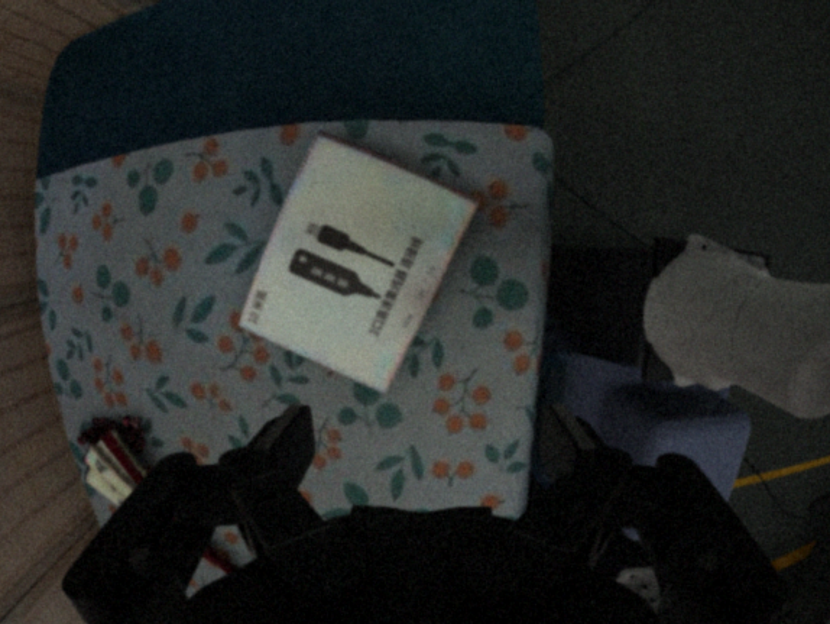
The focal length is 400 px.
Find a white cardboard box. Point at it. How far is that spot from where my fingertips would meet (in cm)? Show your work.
Where the fingertips would meet: at (426, 423), depth ≈ 14.9 cm
White cardboard box: at (339, 248), depth ≈ 35.4 cm
Forward = object depth - fingertip depth = 35.4 - 14.9 = 20.5 cm
Right of the fingertips ≈ -7.8 cm
Down from the fingertips ≈ -11.9 cm
Distance = √(forward² + right² + down²) = √(20.5² + (-7.8)² + (-11.9)²) = 25.0 cm
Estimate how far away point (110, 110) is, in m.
0.349
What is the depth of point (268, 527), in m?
0.065
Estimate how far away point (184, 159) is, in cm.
37.2
